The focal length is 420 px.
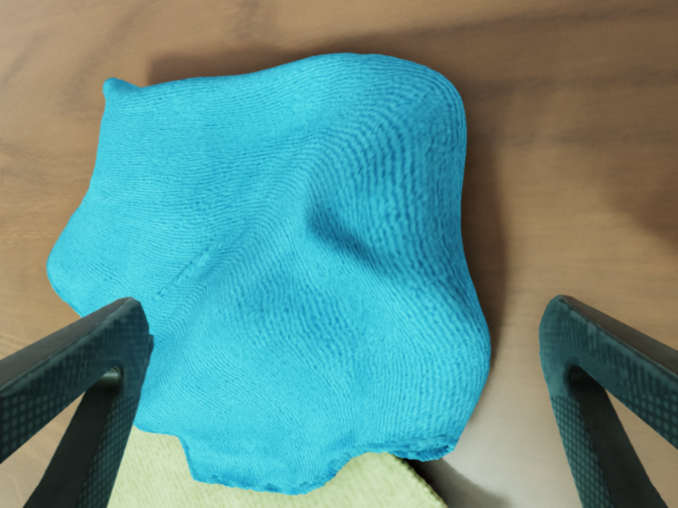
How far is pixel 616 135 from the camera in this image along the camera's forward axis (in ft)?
0.40

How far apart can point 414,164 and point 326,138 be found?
0.05 meters

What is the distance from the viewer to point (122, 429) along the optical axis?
8.5cm

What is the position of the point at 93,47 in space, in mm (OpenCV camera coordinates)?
(-138, -116, 236)

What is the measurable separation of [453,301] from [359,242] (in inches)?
1.27

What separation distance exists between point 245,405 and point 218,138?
0.10 meters

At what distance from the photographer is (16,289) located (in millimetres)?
300

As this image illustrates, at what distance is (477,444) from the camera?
5.89 inches

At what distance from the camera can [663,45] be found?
0.380 ft

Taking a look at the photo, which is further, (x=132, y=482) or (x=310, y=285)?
(x=132, y=482)

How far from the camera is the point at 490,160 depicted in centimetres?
14.0

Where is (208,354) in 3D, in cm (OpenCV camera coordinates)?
(-4.4, 3.4, 14.2)

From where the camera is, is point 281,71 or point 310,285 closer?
point 310,285

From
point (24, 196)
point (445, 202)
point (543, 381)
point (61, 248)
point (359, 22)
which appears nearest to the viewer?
point (445, 202)

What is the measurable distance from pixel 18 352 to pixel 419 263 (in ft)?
0.28

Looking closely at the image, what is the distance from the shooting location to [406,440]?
0.14 m

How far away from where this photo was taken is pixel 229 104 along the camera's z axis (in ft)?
0.53
